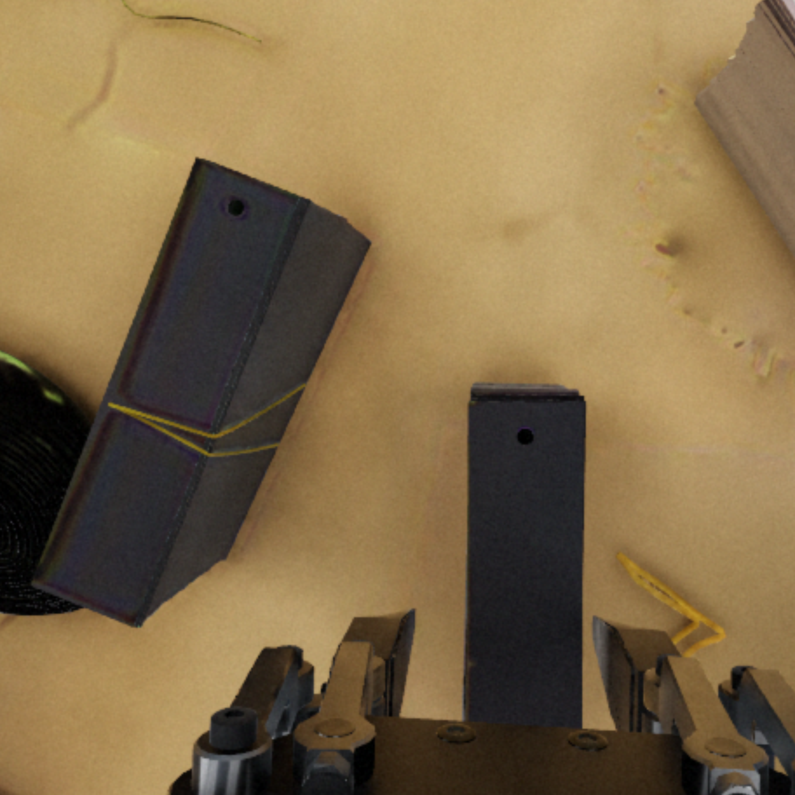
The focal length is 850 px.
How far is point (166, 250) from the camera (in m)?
0.235
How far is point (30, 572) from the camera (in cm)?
28.2
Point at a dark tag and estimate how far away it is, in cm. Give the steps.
Position in the image: (527, 480)
Edges: (467, 564), (582, 565)
Size in pixels = sqrt((582 - 467)^2 + (565 - 564)^2) = 115 px
Real size: about 3.1 cm
Distance from the camera = focal length * real size / size in pixels = 850 * 3.1 / 115 = 22.9 cm
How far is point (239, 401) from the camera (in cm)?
24.6
